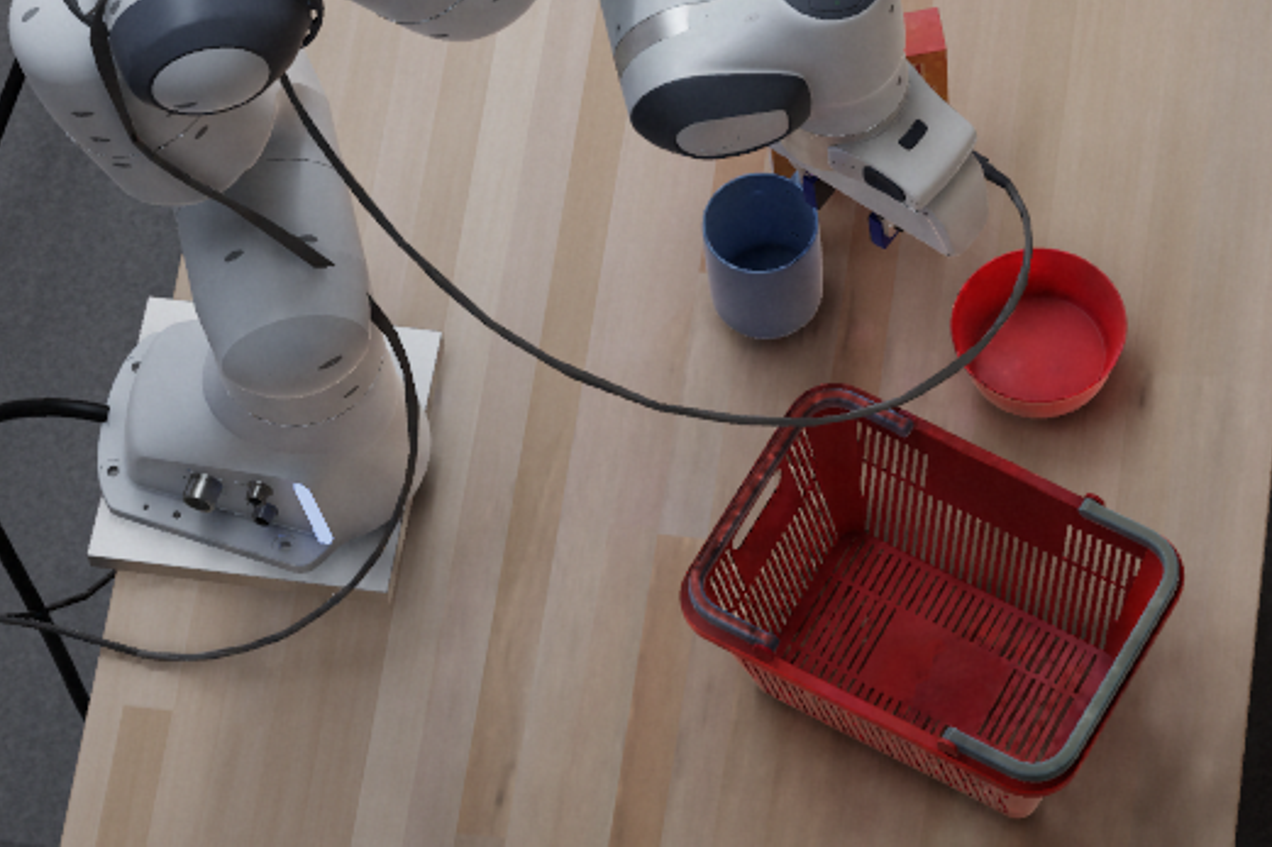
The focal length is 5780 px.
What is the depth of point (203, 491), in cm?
382.6
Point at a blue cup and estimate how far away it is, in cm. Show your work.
Location: (762, 296)
Opposite edges: (759, 173), (767, 339)
Span in the image = √((767 - 759)² + (339 - 173)²) = 166 px
Actual span ≈ 11.6 cm
Distance from the camera = focal length · actual span / span in the image = 5780 · 11.6 / 166 = 403.9 cm
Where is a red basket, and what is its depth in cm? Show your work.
Location: (938, 652)
Opposite edges: (735, 495), (1124, 693)
Span in the image = √((1124 - 735)² + (693 - 495)²) = 436 px
Actual span ≈ 28.3 cm
Distance from the camera = focal length · actual span / span in the image = 5780 · 28.3 / 436 = 375.2 cm
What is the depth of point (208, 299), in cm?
354.7
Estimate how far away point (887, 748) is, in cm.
376.5
